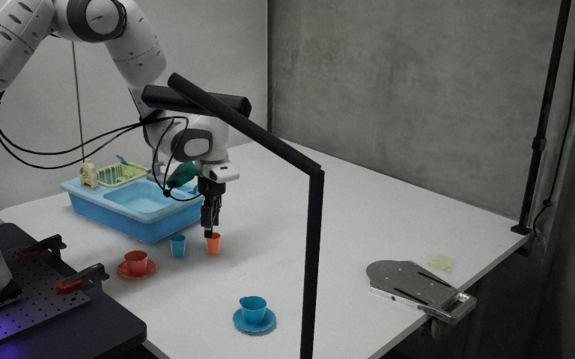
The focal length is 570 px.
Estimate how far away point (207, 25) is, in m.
2.134
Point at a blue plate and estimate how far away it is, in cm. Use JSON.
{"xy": [269, 319], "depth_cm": 130.4}
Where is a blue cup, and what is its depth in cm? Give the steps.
Pixel: (257, 305)
Edges: (253, 296), (253, 324)
Span in pixels = 324 - 296 = 28 px
Physical span: about 6.6 cm
Distance from the camera = focal length * physical span / span in pixels = 570 * 6.6 / 28 = 134.4 cm
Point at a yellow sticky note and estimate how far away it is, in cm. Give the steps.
Pixel: (442, 265)
Edges: (428, 258), (452, 266)
Span in pixels = sqrt((452 - 428)^2 + (266 - 258)^2) = 25 px
Physical span: about 6.9 cm
Distance from the camera = focal length * physical span / span in pixels = 570 * 6.9 / 25 = 157.3 cm
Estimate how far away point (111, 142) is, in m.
1.992
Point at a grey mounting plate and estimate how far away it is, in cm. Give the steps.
Pixel: (412, 286)
Edges: (366, 268), (460, 323)
Span in pixels = sqrt((460 - 366)^2 + (323 - 268)^2) = 109 px
Physical span: about 27.6 cm
Distance from the camera = focal length * physical span / span in pixels = 570 * 27.6 / 109 = 144.3 cm
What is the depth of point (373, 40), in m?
2.095
